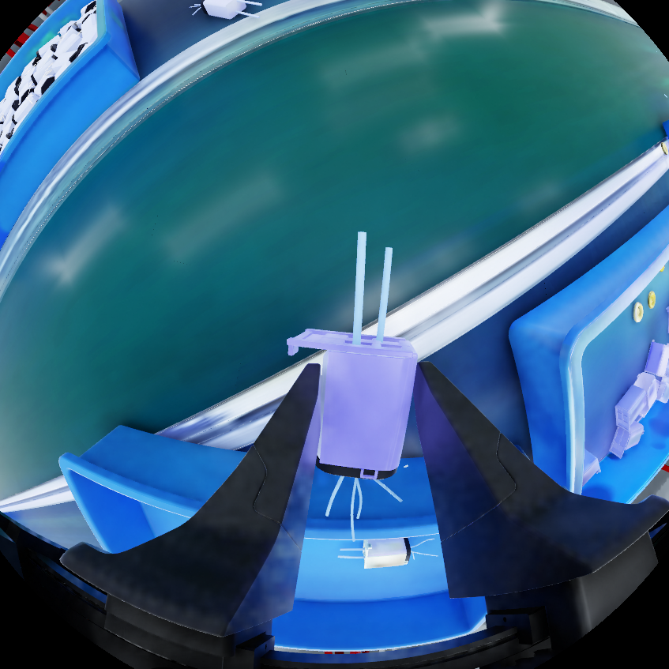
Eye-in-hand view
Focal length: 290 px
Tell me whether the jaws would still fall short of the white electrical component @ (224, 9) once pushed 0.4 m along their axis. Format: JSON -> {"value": false}
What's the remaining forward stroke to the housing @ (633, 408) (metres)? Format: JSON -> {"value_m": 0.025}
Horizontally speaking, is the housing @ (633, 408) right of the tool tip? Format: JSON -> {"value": true}
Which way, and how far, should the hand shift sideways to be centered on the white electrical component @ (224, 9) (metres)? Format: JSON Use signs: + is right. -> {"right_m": -0.119}
